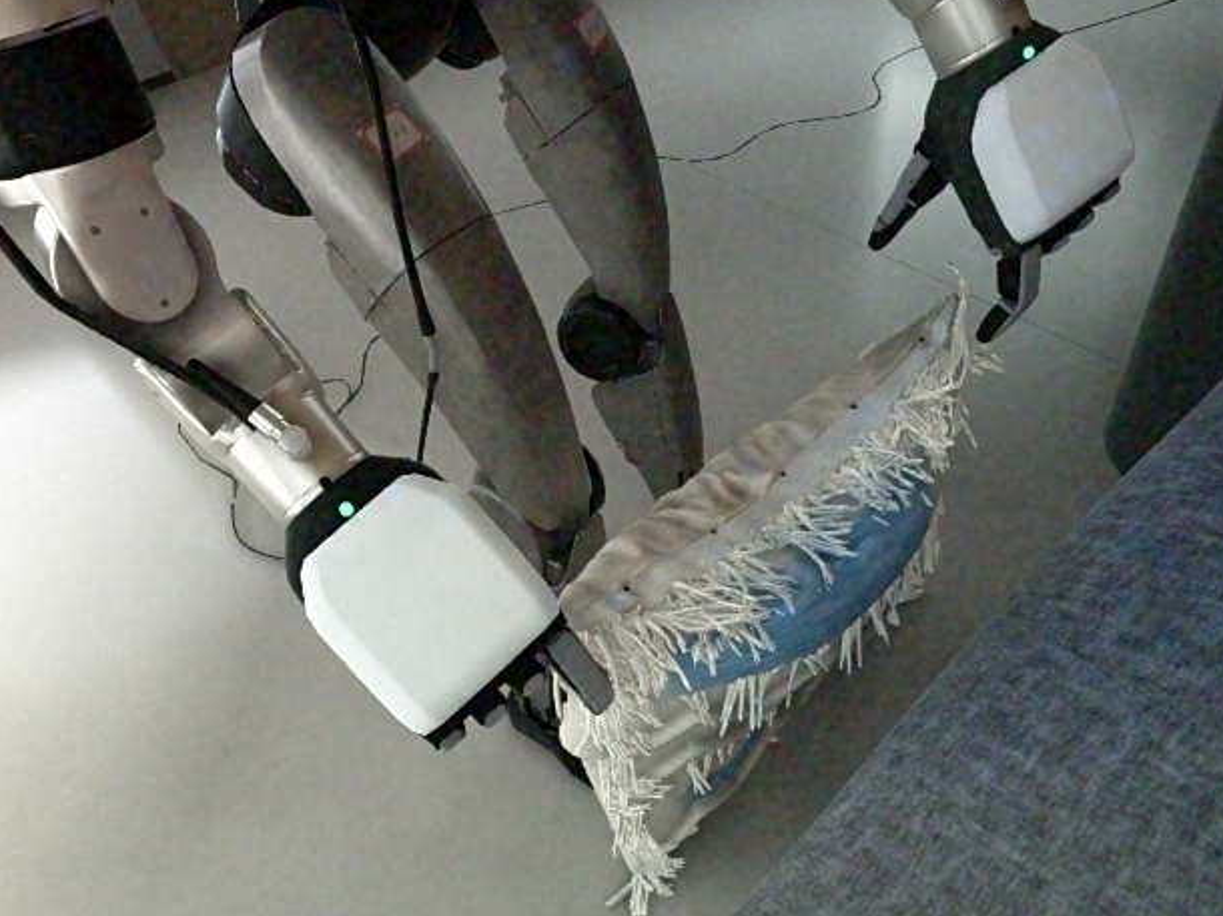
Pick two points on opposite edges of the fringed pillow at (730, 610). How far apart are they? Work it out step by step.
Physical size ~ 43.1 cm
Edge pixels: (588, 775), (972, 334)
Size in the image = sqrt((972 - 588)**2 + (775 - 334)**2) = 585 px
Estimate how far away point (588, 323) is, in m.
0.723
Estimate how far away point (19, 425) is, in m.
1.789
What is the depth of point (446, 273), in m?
0.446
